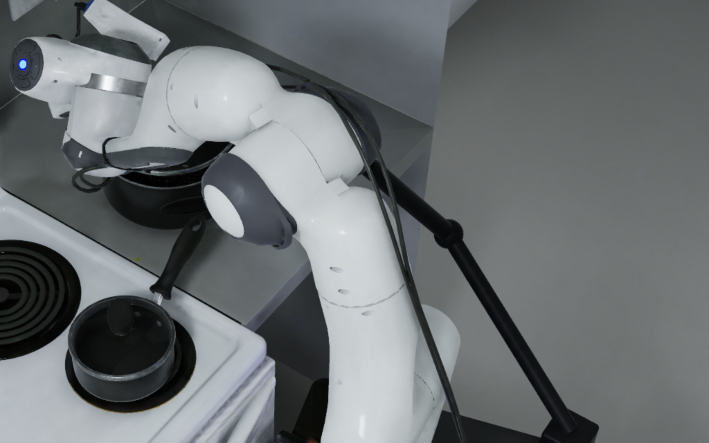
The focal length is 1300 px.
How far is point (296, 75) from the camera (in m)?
1.477
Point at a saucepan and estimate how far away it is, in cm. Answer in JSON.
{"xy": [93, 386], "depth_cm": 181.2}
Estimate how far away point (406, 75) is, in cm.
225.0
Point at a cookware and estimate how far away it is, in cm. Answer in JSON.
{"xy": [122, 331], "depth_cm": 178.2}
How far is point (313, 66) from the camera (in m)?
2.370
